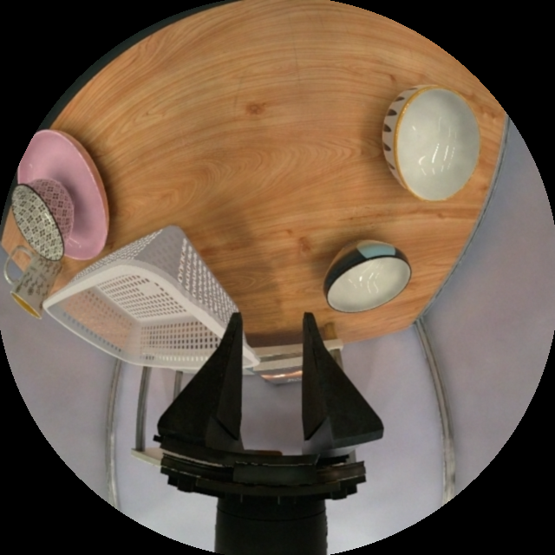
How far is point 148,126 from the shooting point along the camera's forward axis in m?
0.112

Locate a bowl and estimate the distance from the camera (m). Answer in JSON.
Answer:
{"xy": [382, 280], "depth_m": 0.256}

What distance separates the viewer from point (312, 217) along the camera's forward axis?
8.29 inches

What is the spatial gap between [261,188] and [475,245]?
1.487 feet

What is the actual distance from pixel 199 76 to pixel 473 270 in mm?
557

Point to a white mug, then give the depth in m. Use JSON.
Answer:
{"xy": [58, 270], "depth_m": 0.205}

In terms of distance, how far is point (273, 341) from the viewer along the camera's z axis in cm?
48.8

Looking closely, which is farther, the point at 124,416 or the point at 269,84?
the point at 124,416

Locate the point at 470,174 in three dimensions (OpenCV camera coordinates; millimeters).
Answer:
(190, -101, 103)

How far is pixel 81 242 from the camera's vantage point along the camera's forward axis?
0.603ft

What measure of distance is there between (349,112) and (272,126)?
0.071 metres

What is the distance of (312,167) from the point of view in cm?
16.5

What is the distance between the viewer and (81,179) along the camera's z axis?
12.1 centimetres

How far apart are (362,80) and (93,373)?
3.431ft

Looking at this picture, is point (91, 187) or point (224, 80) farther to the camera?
point (91, 187)

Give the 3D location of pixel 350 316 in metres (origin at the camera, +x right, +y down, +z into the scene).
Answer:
(0.163, 0.086, 0.407)

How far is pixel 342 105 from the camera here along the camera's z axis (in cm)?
11.5

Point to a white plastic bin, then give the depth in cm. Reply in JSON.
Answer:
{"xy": [165, 262], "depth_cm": 14.3}

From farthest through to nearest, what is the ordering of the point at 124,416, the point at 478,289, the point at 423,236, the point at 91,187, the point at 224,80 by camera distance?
the point at 124,416 → the point at 478,289 → the point at 423,236 → the point at 91,187 → the point at 224,80

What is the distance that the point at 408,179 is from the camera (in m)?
0.143
